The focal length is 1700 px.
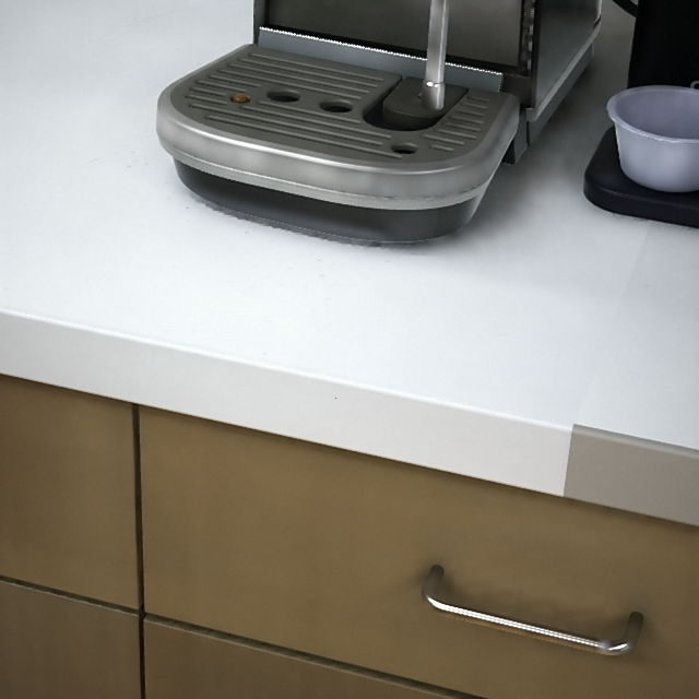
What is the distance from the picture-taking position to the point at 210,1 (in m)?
1.198

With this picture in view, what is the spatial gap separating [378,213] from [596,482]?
0.198 metres

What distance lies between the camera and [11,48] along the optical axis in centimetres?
110.9

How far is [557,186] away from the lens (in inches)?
38.10

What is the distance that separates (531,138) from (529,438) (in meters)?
0.286

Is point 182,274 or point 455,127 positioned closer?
point 182,274

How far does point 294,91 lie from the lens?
0.952 meters

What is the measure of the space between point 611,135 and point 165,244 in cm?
27.9

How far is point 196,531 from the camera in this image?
0.898 m

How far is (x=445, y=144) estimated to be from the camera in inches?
35.23

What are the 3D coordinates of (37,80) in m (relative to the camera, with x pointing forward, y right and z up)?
(1.066, -0.195, 0.169)

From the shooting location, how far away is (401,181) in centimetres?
86.8

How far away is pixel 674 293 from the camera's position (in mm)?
867

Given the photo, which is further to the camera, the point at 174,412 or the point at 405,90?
the point at 405,90

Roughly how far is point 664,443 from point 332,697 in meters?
0.271

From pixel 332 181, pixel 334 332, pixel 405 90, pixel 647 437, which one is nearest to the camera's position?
pixel 647 437

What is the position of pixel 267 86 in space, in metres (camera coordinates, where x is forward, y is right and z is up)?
(0.953, -0.046, 0.147)

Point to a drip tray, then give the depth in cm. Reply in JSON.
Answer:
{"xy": [247, 107], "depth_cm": 92.7}
